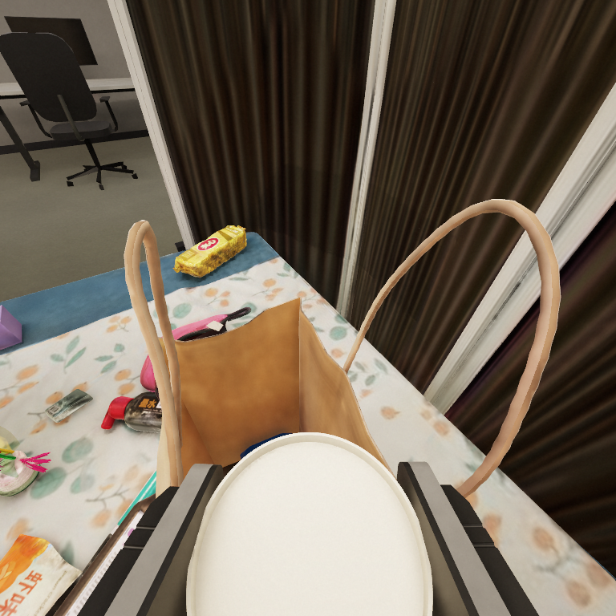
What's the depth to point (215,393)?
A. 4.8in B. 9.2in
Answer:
B
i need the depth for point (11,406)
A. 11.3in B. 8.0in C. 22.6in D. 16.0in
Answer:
D
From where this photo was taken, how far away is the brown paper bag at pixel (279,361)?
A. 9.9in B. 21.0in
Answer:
A
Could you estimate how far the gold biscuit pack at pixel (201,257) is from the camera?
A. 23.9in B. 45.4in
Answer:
A
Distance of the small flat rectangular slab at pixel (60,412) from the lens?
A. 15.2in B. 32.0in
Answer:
A
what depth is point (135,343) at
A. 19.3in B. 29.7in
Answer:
A
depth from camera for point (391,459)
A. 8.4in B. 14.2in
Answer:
B
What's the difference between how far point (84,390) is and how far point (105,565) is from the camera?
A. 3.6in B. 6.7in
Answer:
B
